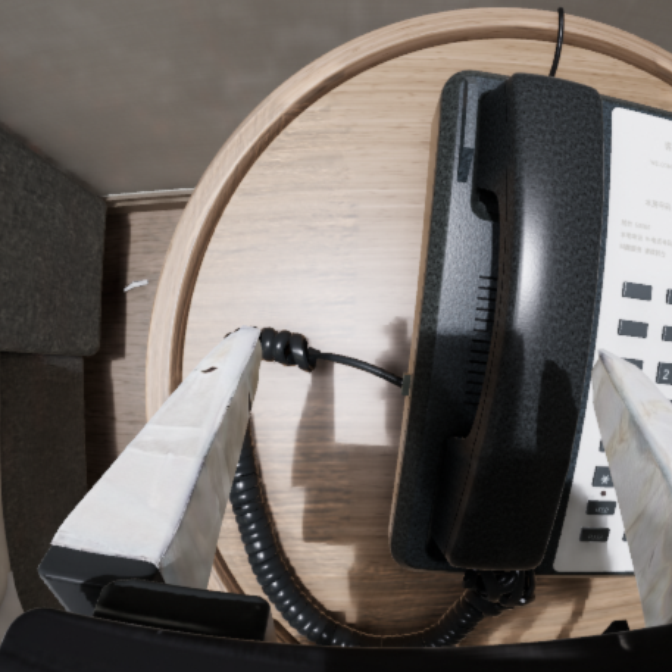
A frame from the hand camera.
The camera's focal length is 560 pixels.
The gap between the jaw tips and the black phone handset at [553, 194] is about 3.5 inches.
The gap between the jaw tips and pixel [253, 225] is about 6.6 inches.
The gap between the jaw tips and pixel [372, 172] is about 6.5 inches.
